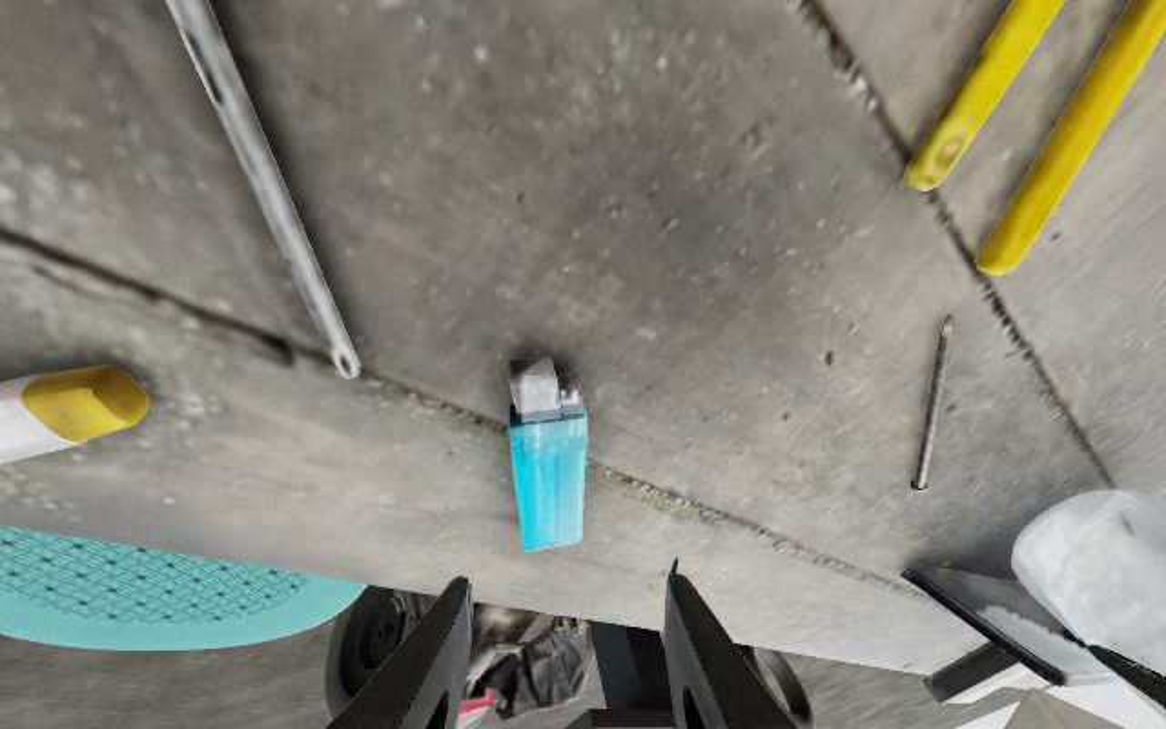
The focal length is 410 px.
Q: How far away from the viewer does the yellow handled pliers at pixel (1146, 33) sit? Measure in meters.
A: The yellow handled pliers at pixel (1146, 33) sits 0.103m from the camera.
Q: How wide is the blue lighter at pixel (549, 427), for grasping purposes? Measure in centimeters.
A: From the image, the width of the blue lighter at pixel (549, 427) is estimated at 2.3cm.
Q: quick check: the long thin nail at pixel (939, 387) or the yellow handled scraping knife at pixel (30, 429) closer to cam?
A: In the depth comparison of the long thin nail at pixel (939, 387) and the yellow handled scraping knife at pixel (30, 429), the closer one is the yellow handled scraping knife.
